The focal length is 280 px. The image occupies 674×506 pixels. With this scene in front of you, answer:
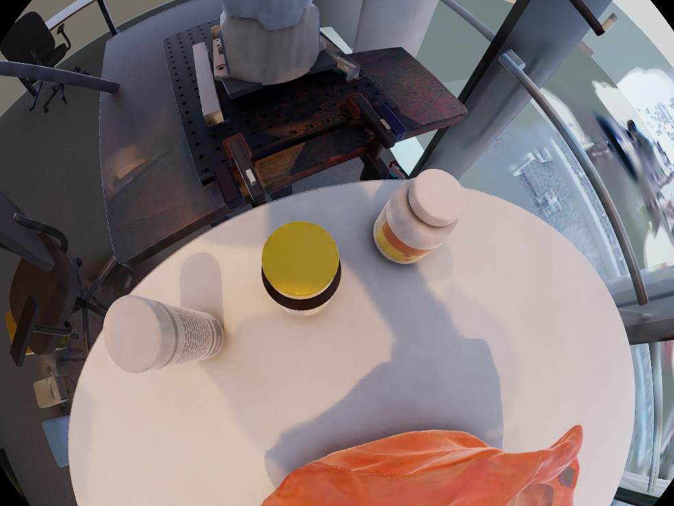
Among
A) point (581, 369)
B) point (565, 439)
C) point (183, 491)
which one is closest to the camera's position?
point (565, 439)

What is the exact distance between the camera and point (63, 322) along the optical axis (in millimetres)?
685

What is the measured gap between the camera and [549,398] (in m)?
0.233

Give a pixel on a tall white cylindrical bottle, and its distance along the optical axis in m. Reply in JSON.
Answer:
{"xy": [200, 336], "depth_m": 0.167}

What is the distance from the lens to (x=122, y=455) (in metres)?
0.170

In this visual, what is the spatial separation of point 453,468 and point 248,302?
20.4 cm

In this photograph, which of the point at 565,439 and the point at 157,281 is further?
the point at 157,281

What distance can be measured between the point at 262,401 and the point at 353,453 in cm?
9.0

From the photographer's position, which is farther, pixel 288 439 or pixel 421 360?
pixel 421 360

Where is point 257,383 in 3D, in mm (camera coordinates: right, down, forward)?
(-70, 113, 216)

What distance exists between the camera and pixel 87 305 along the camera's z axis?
1.001 m

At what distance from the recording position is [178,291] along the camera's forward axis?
230 millimetres

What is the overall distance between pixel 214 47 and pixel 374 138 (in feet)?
1.054

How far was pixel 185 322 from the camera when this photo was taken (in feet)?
0.490

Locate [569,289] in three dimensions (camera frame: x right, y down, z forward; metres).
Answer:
(0.311, 0.049, 0.276)

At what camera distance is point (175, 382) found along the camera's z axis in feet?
0.674

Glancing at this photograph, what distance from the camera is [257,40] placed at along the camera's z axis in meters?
0.269

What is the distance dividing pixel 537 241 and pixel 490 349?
0.157 meters
